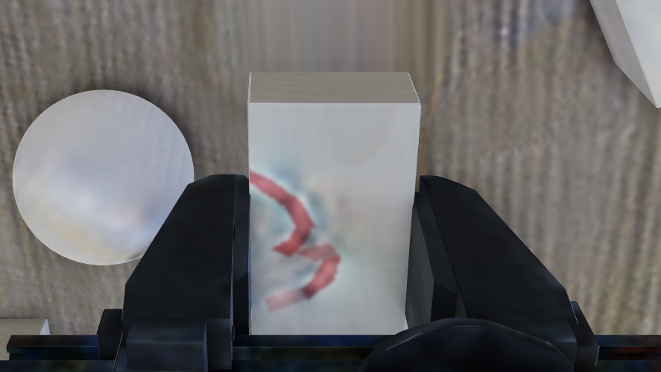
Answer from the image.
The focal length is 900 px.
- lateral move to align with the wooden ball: 5 centimetres to the left.
